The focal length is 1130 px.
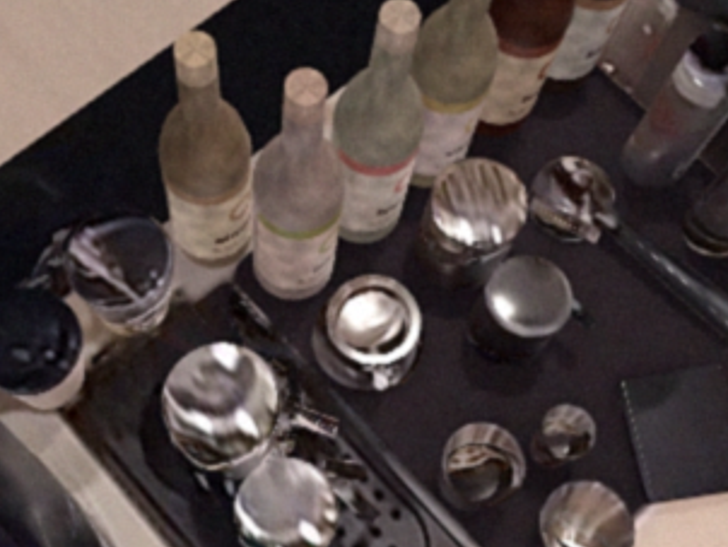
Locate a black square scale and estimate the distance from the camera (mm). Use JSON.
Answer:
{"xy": [678, 422], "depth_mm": 923}

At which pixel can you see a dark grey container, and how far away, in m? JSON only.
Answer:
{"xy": [536, 302], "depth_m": 0.872}

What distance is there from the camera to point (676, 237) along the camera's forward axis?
100.1 centimetres

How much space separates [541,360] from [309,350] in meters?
0.193

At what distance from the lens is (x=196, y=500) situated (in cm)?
88.5

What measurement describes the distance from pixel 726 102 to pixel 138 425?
52.2 centimetres

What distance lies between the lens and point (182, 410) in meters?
0.814

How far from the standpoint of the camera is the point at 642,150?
0.975 m

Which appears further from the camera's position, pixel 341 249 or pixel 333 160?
pixel 341 249

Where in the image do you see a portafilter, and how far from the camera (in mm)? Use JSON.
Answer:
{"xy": [560, 181], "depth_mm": 969}

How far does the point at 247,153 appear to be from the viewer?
2.650 feet

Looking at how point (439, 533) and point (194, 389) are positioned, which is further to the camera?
point (439, 533)

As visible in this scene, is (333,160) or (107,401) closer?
(333,160)

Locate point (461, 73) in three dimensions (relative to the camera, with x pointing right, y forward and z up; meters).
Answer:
(0.071, 0.822, 0.146)

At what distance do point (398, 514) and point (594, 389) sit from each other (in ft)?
0.638

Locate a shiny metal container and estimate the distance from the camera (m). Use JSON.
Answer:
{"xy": [464, 232], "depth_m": 0.871}

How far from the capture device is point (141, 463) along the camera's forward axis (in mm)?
891

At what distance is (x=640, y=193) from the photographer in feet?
3.324

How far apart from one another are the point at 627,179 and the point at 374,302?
0.889ft

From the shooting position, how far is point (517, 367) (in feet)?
3.105

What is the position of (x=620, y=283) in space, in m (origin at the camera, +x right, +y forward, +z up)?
(0.220, 0.981, -0.008)
